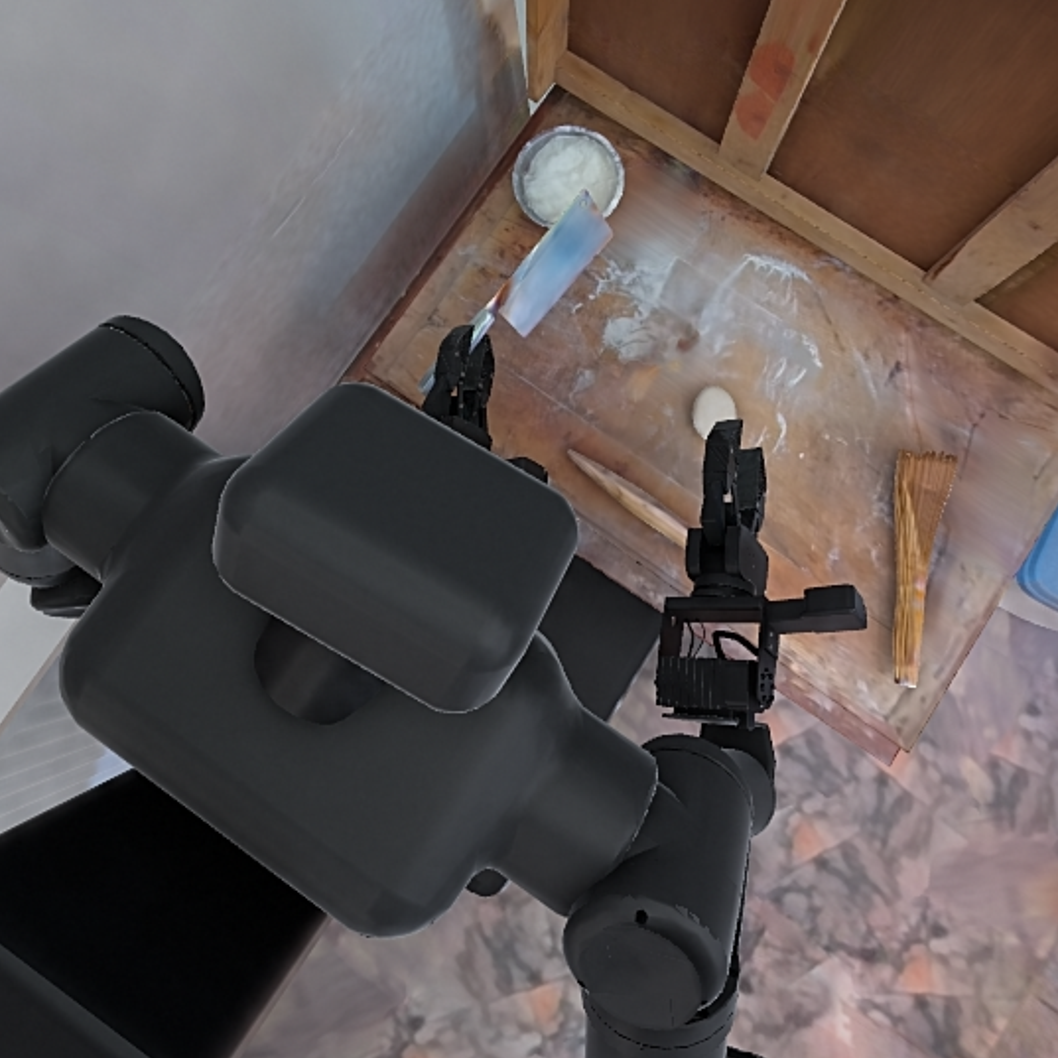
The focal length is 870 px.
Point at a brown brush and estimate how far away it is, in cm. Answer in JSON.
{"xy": [926, 503], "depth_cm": 109.8}
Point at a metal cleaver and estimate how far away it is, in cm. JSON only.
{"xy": [530, 292], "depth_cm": 104.9}
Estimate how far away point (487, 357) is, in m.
1.02
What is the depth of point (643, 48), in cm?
105.8
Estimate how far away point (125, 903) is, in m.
0.40
